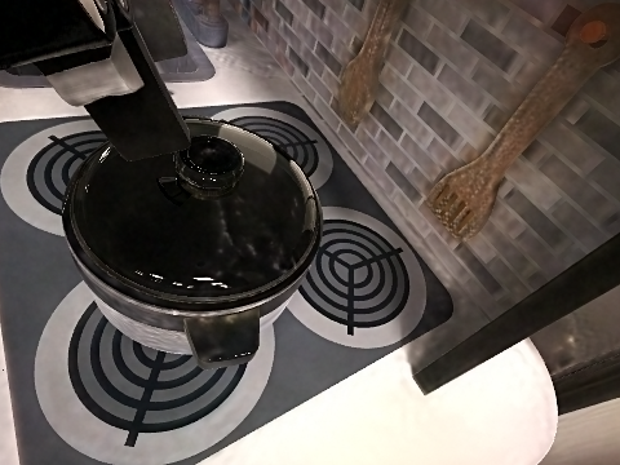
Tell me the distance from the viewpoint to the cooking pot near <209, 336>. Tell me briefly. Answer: Approximately 5.9 in.
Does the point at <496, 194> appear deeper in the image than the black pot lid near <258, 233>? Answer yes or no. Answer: Yes
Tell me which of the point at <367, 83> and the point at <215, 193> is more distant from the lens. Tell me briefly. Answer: the point at <367, 83>
